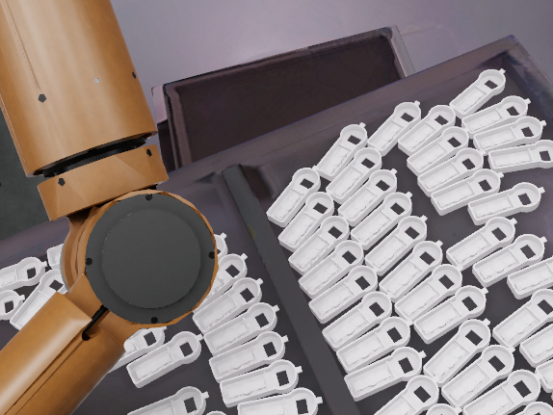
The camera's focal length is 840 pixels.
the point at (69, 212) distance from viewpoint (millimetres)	494
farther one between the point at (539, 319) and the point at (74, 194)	point at (539, 319)
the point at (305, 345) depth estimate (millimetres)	582
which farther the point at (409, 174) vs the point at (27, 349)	point at (409, 174)
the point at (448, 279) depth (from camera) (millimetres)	608
